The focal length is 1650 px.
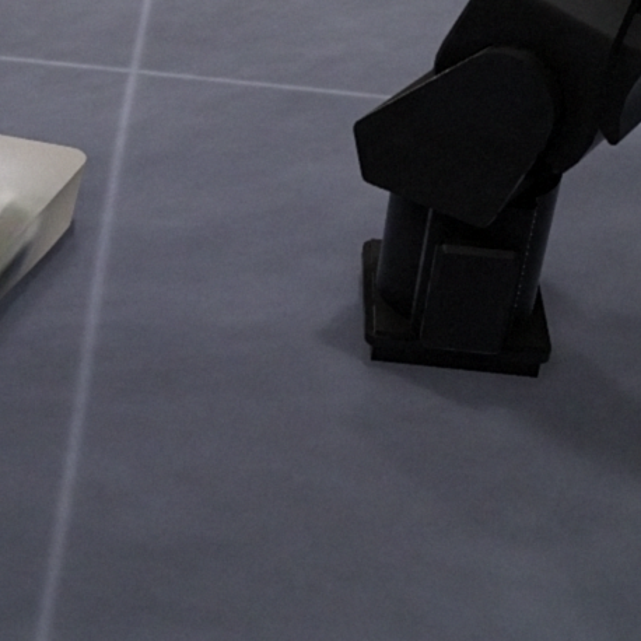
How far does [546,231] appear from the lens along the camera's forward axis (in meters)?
0.57

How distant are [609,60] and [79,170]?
0.21 metres

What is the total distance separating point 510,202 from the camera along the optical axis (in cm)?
54.5

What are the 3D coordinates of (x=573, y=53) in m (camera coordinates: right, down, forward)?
(0.075, -0.080, 0.497)

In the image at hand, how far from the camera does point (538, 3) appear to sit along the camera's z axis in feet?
1.63

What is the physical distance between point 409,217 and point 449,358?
5.3 cm

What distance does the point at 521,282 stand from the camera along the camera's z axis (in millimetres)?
575

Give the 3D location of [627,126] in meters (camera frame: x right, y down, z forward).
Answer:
(0.093, -0.059, 0.508)

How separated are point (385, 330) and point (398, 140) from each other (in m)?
0.07

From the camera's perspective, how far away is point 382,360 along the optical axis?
0.58m

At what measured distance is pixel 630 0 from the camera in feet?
1.60

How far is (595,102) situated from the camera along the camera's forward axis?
50.0cm

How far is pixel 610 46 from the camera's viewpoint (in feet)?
1.61

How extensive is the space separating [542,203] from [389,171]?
0.06m

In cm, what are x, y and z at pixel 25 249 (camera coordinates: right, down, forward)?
(-10.7, -2.5, 59.0)

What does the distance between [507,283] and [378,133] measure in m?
0.07

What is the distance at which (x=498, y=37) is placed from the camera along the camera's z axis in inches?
19.97
